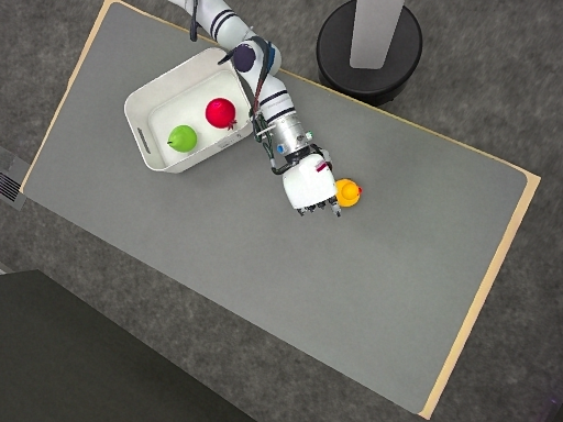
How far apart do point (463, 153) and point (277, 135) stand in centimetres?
46.7

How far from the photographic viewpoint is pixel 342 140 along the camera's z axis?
2.585ft

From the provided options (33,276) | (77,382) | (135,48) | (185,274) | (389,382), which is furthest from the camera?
(33,276)

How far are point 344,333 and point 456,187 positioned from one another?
435mm

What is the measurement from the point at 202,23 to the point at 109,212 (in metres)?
0.56

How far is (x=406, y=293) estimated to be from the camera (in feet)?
2.44

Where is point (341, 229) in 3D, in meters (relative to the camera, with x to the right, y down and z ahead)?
(0.146, 0.044, 0.776)

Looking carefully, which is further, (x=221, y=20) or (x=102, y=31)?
(x=102, y=31)

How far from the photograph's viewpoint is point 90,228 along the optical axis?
87.7 cm

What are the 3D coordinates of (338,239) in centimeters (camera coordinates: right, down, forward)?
(13.8, 6.8, 77.6)

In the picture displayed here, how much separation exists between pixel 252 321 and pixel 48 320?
1200 mm

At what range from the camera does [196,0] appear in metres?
0.53

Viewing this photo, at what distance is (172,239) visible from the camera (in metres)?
0.84

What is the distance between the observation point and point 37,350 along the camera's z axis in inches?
49.70

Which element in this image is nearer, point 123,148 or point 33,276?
point 123,148

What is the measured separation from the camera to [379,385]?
743 millimetres

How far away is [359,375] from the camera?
751 mm
